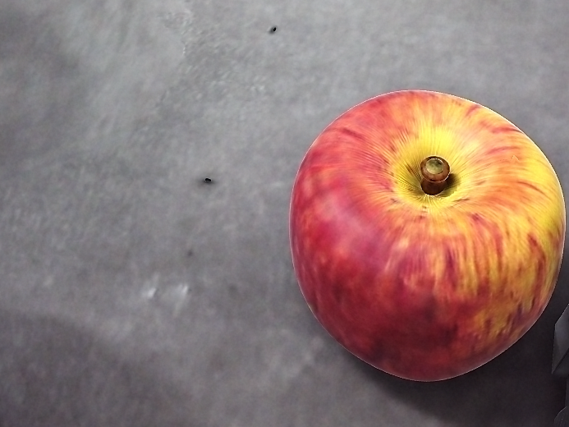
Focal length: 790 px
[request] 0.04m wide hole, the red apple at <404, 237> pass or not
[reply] No
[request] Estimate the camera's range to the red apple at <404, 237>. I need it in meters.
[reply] 0.178m
